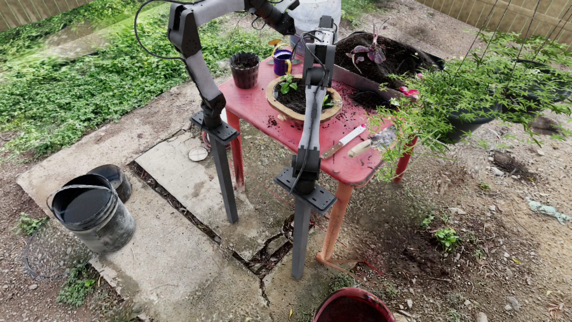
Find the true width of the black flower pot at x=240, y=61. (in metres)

Around 0.12 m

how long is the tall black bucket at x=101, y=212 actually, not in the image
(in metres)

Around 0.42 m

